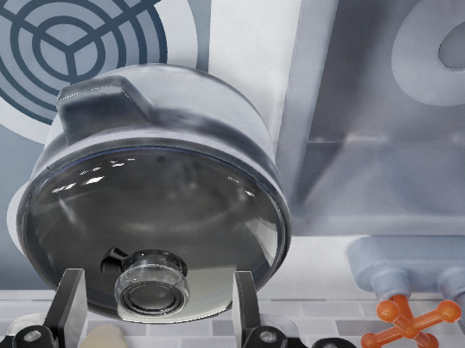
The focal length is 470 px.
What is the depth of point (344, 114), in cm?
32.3
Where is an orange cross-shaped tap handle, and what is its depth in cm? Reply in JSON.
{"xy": [426, 341], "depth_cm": 27.6}
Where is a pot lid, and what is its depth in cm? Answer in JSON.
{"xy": [181, 207], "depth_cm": 17.6}
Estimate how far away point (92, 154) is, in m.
0.174
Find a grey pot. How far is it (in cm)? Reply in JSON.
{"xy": [177, 85], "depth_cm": 20.0}
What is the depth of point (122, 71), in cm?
21.1
